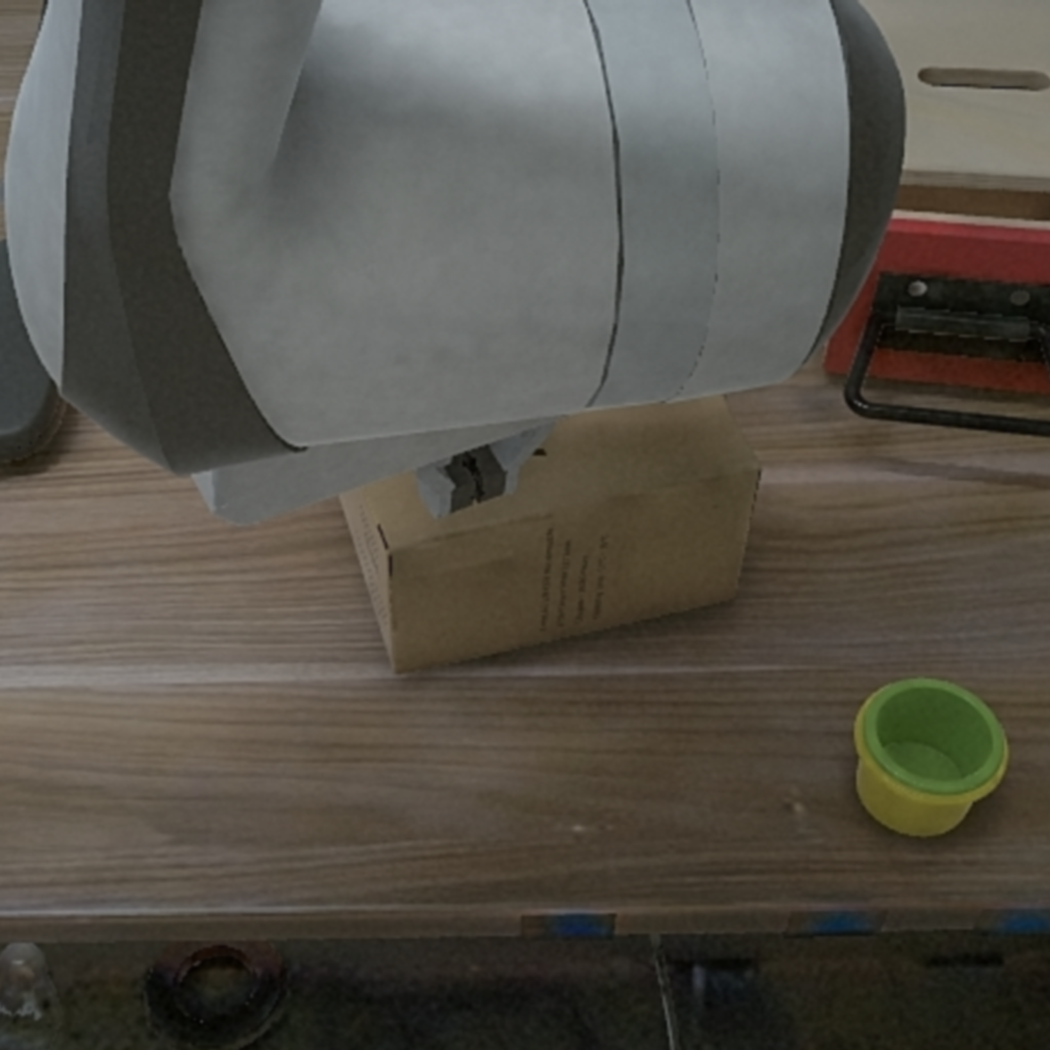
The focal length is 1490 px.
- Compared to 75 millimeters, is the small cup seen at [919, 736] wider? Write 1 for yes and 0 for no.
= 0
